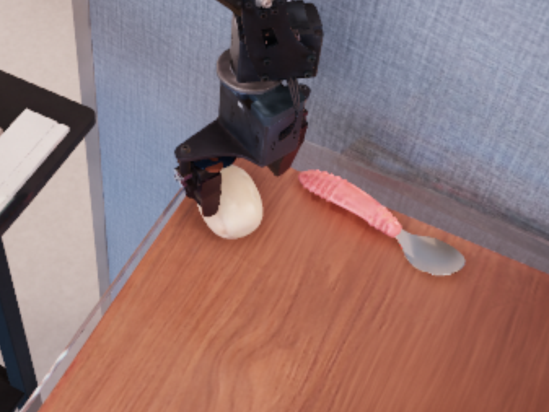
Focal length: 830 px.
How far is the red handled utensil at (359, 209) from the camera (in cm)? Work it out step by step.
True span ≈ 13.0 cm
Opposite edges: (299, 172), (457, 271)
Span in the image = √((457 - 299)² + (271 - 172)²) = 186 px
Depth = focal length × true span / span in the image = 830 × 13.0 / 186 = 58.0 cm
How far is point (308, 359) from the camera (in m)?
0.526
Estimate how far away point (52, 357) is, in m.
1.308
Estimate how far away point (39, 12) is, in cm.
181.9
